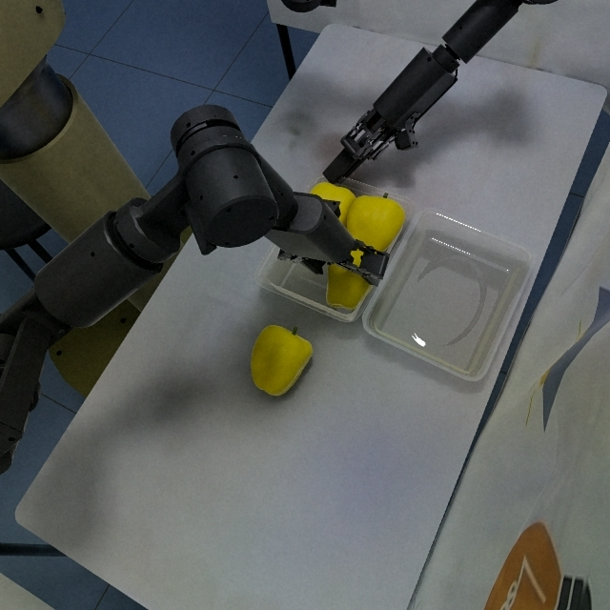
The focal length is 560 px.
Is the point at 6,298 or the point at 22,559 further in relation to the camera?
the point at 6,298

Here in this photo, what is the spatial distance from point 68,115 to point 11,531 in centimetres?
123.4

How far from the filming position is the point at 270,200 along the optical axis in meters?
0.409

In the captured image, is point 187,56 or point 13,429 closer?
point 13,429

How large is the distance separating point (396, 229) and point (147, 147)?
1.461 metres

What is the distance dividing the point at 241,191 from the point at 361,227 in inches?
15.20

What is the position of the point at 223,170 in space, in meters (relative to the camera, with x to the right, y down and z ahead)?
(-0.059, -0.098, 0.405)

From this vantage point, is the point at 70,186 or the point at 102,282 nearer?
the point at 102,282

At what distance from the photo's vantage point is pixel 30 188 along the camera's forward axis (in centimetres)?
74.8

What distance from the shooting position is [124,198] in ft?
2.800

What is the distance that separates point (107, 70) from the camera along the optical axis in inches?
85.52

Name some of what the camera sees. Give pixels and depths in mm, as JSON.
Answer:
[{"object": "yellow pepper", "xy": [272, 355], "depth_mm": 702}]

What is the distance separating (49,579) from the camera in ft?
4.650

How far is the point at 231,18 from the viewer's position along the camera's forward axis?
2.186 meters

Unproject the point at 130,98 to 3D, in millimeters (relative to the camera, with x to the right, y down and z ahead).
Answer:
(-655, -773, 2088)

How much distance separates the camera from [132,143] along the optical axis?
6.537ft

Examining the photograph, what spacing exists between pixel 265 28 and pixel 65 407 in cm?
155.1

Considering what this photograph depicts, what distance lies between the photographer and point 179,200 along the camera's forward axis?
44.4 centimetres
